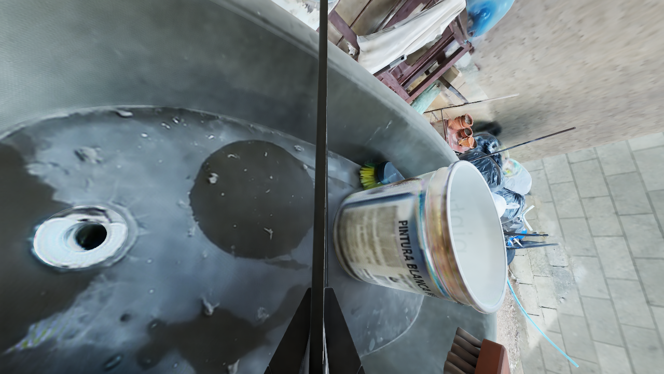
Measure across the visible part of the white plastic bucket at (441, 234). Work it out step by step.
Actual span ≈ 23.7 cm
Edges: (350, 276), (502, 228)
Span in pixels = sqrt((502 - 350)^2 + (276 - 228)^2) = 159 px
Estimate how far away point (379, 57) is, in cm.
114.3
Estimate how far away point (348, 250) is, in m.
0.32
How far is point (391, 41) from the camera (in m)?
1.06
